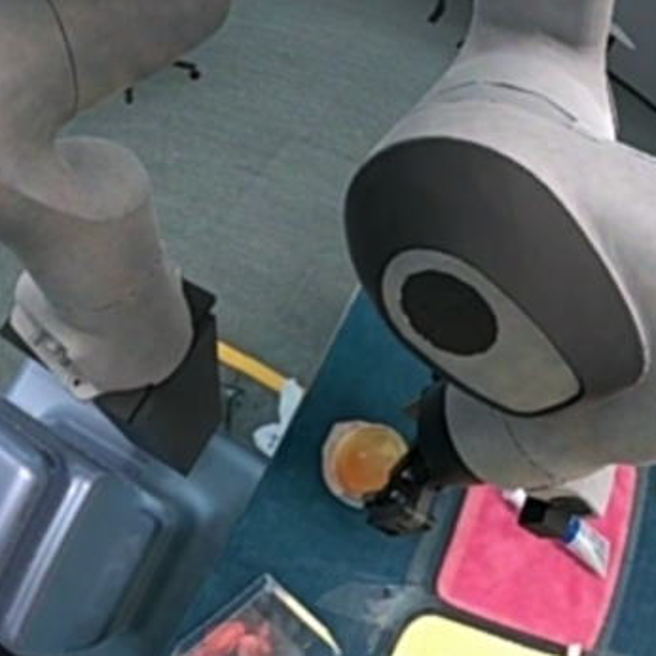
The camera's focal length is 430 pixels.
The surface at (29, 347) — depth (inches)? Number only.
15.5
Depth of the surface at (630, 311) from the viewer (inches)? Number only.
4.0
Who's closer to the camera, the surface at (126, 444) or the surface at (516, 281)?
surface at (516, 281)
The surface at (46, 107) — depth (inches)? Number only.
5.8
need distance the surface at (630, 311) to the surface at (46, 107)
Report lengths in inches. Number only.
9.0
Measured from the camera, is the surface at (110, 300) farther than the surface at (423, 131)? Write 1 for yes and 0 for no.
1
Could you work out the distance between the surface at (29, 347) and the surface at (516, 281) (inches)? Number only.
18.7
